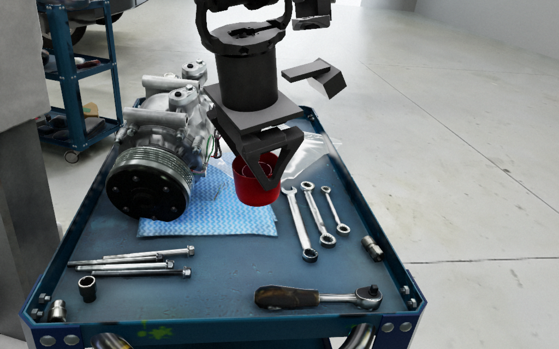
* **nearest pick (the upright socket near column 90, row 286, the silver metal compressor near column 136, row 181):** upright socket
* **more distant: the long steel bolt near column 161, row 259 or the spot at column 547, row 271:** spot at column 547, row 271
* **the silver combination wrench near column 309, row 259 z-depth (centimeters):** 49.4
* **range to the dark handled ratchet near column 296, row 295 (centimeters):** 42.1
